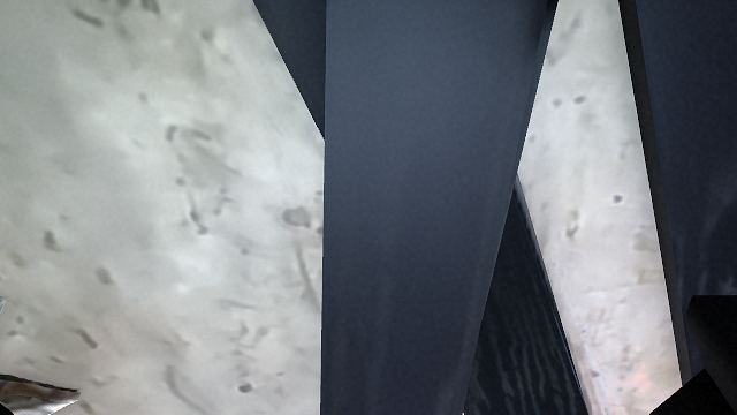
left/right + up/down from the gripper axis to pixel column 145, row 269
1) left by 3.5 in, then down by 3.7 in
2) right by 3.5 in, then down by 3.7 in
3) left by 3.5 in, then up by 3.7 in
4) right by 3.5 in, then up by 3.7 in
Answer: 1)
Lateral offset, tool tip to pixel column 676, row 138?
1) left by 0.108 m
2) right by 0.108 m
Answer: 2)
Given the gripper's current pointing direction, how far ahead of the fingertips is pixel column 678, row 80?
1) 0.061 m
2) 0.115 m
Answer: 2)
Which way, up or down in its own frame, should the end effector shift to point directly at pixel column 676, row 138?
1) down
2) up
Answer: 1)
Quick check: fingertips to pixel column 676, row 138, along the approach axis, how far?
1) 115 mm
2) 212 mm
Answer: 1)
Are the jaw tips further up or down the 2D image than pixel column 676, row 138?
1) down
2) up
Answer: 1)
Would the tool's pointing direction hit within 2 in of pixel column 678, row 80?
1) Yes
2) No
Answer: 2)
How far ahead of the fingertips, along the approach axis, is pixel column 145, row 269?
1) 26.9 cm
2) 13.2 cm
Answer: 2)
